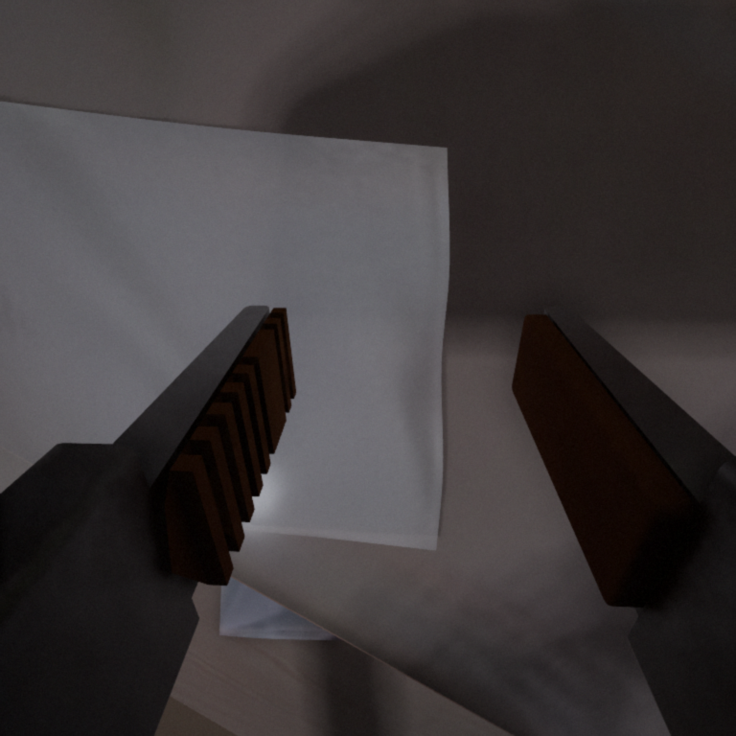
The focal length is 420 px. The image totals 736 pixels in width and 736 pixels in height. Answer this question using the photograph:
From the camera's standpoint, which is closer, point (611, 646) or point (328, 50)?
point (328, 50)

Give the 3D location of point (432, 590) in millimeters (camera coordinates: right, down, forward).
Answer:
(16, 56, 107)

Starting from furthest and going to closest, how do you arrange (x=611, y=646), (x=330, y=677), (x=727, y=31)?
(x=330, y=677), (x=611, y=646), (x=727, y=31)

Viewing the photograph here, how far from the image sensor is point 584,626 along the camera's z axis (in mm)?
106

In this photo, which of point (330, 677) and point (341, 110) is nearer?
point (341, 110)

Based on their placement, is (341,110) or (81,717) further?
(341,110)

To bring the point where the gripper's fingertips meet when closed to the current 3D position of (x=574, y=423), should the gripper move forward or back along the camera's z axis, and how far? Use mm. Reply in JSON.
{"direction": "back", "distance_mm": 23}

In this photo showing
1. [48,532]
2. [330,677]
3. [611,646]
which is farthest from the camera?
[330,677]

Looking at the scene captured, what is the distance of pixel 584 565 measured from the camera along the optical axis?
103mm

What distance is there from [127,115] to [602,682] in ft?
0.578

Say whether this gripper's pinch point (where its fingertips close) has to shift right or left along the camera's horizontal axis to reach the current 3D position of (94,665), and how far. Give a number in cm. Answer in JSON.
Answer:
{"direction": "left", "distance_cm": 2.4}

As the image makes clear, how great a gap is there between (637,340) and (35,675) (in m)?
0.107

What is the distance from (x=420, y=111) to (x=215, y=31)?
0.045 meters

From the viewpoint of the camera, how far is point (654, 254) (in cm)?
9.0

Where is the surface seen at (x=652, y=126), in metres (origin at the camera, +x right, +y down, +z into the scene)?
(0.057, -0.049, 0.085)

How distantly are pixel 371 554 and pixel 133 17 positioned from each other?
130mm

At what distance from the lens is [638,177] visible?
0.087 metres

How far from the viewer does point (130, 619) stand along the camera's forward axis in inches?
1.27

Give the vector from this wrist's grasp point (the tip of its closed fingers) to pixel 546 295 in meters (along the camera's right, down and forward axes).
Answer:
(0.033, -0.013, 0.022)

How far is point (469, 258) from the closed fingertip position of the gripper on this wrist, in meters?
0.034

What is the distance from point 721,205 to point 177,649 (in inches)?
4.67

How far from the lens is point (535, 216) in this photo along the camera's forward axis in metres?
0.090

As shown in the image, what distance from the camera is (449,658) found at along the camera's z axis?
0.110m

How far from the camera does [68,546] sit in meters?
0.026

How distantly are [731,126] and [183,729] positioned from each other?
181.3 centimetres

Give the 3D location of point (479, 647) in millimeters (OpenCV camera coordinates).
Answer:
(29, 72, 109)

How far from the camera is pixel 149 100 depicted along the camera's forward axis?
9.0 centimetres
